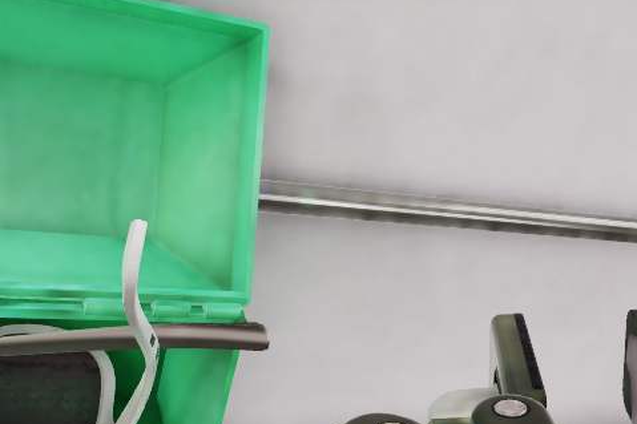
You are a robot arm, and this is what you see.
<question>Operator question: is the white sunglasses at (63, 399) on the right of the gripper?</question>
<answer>No</answer>
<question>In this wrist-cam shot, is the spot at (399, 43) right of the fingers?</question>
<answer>No</answer>
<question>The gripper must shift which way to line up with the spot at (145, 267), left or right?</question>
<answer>Should be left.</answer>
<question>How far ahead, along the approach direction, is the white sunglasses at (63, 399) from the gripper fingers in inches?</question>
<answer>Around 3.0 in forward.</answer>
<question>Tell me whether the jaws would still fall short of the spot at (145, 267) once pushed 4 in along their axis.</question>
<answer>No</answer>
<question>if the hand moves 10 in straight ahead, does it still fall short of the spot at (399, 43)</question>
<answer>No</answer>
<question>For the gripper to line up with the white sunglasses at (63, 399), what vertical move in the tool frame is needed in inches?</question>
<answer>Looks like 2.0 in down.</answer>
